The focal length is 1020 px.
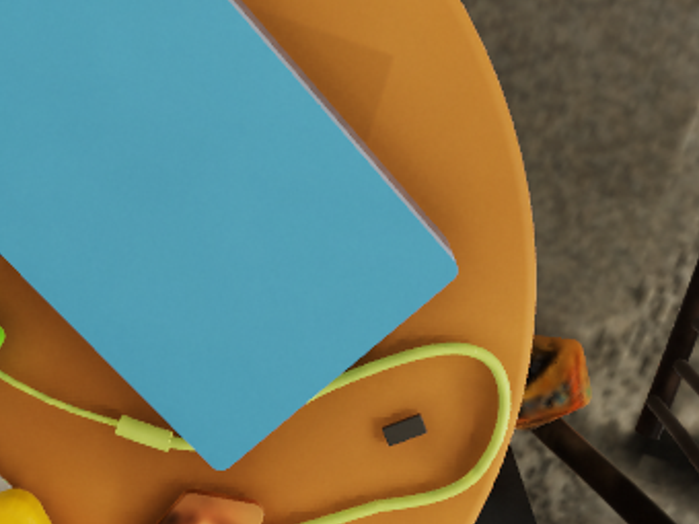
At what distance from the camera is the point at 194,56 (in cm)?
23.9

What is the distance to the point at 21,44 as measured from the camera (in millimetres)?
240

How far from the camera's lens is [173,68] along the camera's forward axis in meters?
0.240

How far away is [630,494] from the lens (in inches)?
36.78

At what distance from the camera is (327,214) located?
0.805ft

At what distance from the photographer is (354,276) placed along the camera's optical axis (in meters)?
0.248

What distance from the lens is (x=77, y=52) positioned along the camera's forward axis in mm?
240

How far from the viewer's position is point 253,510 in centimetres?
29.4

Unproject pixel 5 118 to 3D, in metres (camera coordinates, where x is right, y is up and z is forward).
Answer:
(-0.080, 0.033, 0.243)

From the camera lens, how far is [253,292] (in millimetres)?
250

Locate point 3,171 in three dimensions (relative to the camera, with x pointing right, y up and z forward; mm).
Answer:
(-82, 21, 246)
